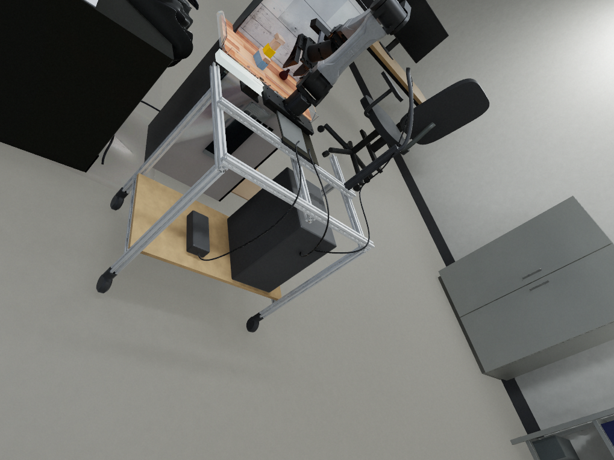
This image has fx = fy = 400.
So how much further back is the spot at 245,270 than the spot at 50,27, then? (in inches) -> 11.6
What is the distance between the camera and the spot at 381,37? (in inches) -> 41.8
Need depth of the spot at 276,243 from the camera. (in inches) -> 44.4
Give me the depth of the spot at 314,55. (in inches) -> 53.4
